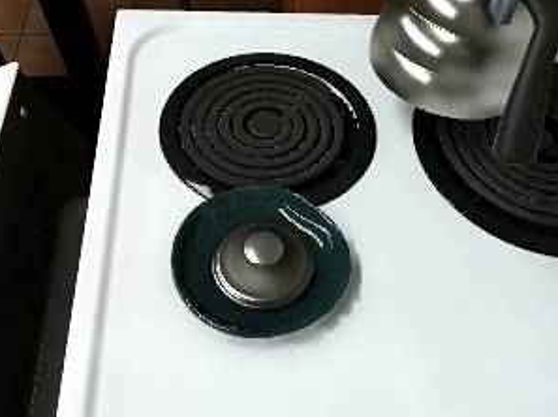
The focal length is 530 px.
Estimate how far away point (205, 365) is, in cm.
36.3
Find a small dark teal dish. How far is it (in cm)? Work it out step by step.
Position in the image: (222, 316)
Opposite edges: (171, 262), (351, 262)
Size in pixels = 351 - 171 = 180 px
Actual size ≈ 13.0 cm
Depth = focal length × actual size / size in pixels = 530 × 13.0 / 180 = 38.3 cm
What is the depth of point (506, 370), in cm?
38.2
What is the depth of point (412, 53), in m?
0.386
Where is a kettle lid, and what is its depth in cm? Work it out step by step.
Position in the image: (250, 263)
Opposite edges: (212, 263), (313, 263)
Size in pixels = 313 - 212 = 101 px
Actual size ≈ 7.4 cm
Depth = focal length × actual size / size in pixels = 530 × 7.4 / 101 = 38.8 cm
